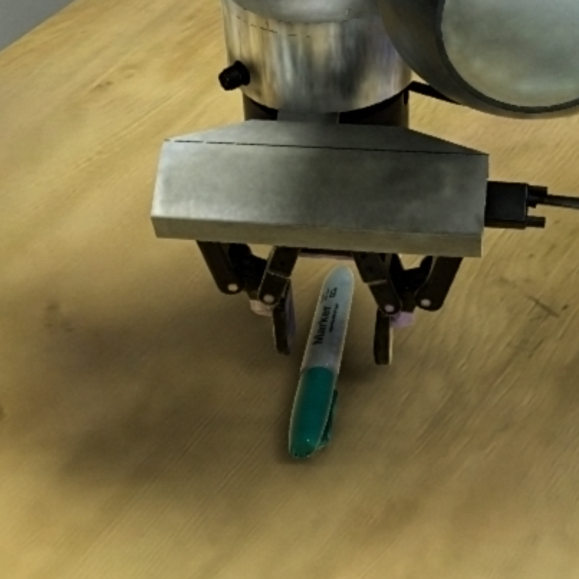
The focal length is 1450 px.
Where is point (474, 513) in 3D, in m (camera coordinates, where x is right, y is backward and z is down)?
(0.089, -0.699, 0.108)

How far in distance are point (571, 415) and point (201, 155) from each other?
26.5 cm

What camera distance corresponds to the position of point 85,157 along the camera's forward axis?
3.038 feet

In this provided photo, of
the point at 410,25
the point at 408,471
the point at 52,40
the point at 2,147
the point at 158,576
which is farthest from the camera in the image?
the point at 52,40

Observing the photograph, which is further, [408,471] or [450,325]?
[450,325]

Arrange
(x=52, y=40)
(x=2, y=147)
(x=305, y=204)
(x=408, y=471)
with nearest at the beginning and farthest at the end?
(x=305, y=204)
(x=408, y=471)
(x=2, y=147)
(x=52, y=40)

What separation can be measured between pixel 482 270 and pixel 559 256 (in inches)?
1.83

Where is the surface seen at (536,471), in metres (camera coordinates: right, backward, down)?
(0.122, -0.717, 0.090)

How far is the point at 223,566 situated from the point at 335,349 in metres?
0.139

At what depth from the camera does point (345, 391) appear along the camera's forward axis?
0.763 meters

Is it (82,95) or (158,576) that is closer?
(158,576)

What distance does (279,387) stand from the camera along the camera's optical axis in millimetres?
767

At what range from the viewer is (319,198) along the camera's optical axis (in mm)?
578

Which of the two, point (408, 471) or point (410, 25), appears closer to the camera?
point (410, 25)

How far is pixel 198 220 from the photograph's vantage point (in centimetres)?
58.3

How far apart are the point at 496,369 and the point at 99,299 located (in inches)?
8.94

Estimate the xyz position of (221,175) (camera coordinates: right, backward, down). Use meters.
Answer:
(-0.027, -0.587, -0.046)

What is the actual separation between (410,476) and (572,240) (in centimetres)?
20.6

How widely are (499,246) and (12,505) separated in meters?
0.320

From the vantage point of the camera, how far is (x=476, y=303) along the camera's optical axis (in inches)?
31.89

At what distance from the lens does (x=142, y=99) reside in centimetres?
97.2

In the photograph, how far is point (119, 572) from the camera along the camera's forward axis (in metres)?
0.679

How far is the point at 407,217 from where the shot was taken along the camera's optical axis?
1.871ft
